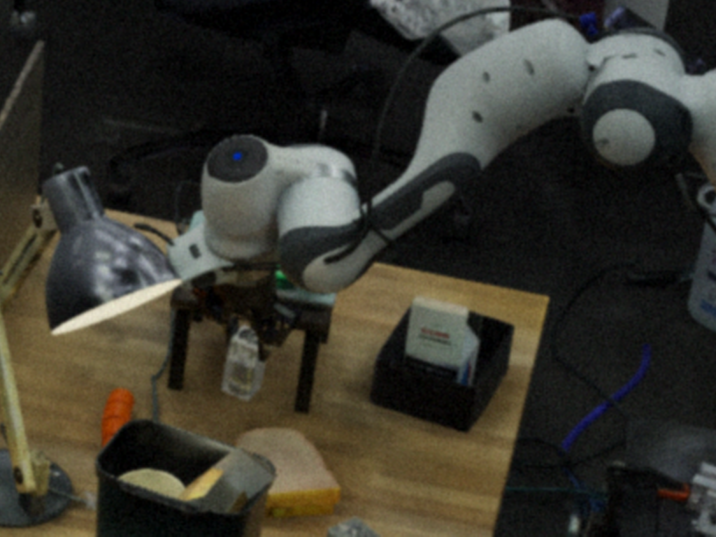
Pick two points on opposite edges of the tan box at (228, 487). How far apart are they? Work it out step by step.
True size: about 5.7 cm
Opposite edges: (212, 467), (243, 506)
Size in the image = sqrt((243 - 212)^2 + (506 - 467)^2) = 50 px
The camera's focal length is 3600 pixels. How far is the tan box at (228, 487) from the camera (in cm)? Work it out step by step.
Depth = focal length * true size / size in the image = 3600 * 5.7 / 50 = 410.4 cm
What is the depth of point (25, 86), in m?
4.53
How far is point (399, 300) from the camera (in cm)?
472.1
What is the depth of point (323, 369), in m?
4.57
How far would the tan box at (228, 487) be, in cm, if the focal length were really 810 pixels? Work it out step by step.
Depth = focal length * true size / size in the image = 810 * 5.7 / 50 = 92.3 cm
